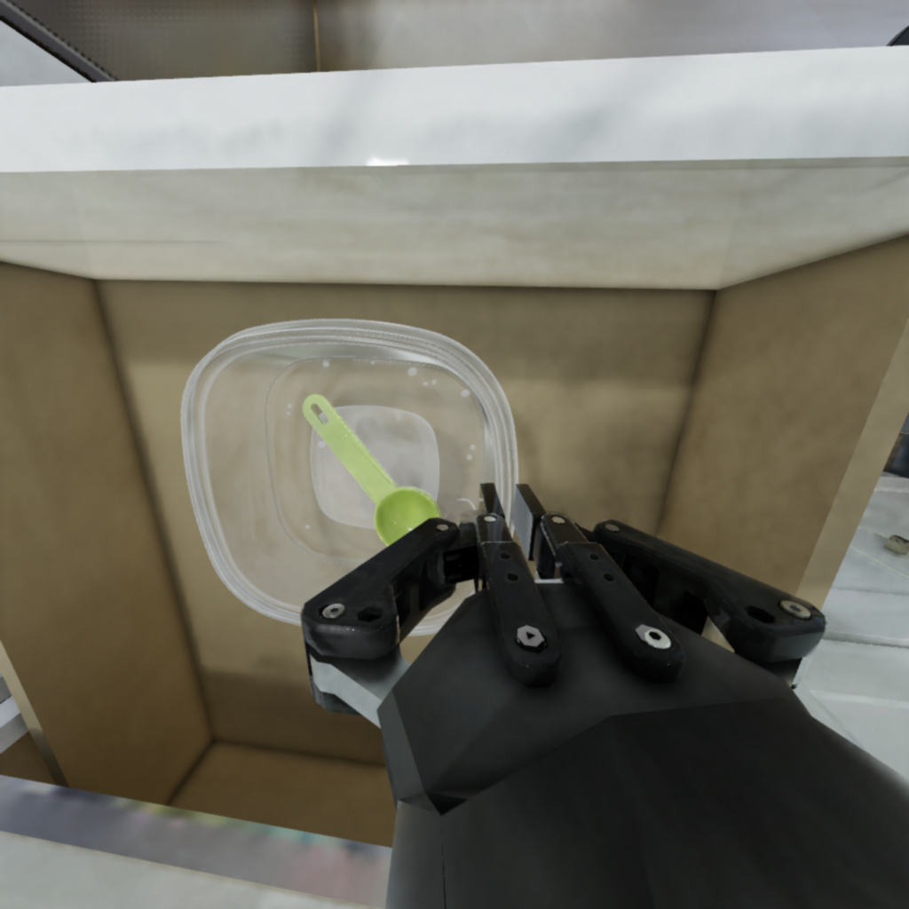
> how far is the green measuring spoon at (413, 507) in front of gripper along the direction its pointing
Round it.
Around 4 cm.
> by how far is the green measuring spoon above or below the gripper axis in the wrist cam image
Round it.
Down 2 cm.
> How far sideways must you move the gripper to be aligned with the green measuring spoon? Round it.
Left 5 cm.
